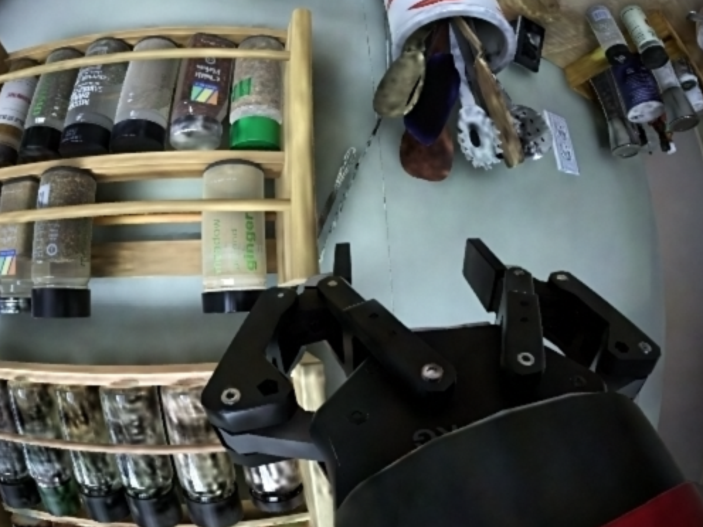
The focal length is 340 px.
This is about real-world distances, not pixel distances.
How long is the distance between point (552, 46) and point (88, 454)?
851 mm

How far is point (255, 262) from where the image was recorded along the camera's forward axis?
217 millimetres

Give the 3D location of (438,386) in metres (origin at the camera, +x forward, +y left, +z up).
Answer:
(0.072, -0.020, -0.028)

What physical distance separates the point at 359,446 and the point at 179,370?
0.643ft

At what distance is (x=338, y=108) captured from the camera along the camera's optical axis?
33.7 cm

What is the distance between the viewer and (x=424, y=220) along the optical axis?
14.03 inches

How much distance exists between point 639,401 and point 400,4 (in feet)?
2.903

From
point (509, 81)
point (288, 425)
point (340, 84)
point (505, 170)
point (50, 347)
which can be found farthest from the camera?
point (509, 81)

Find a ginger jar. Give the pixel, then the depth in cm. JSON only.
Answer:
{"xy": [234, 237], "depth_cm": 21.0}

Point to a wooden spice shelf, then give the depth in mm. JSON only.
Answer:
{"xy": [296, 140], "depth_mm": 212}

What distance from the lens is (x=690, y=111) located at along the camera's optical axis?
0.302 metres

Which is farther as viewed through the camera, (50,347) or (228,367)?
(50,347)

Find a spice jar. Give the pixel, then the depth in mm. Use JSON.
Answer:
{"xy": [61, 252], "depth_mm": 167}

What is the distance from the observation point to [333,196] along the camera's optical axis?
0.319m

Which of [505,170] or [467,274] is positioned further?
[505,170]

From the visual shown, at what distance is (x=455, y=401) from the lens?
74mm

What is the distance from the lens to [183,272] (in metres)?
0.259

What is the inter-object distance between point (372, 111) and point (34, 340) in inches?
16.63

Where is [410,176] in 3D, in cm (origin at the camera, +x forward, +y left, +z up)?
(35.7, -6.4, 9.5)

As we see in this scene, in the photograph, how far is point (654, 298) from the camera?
22.78 inches
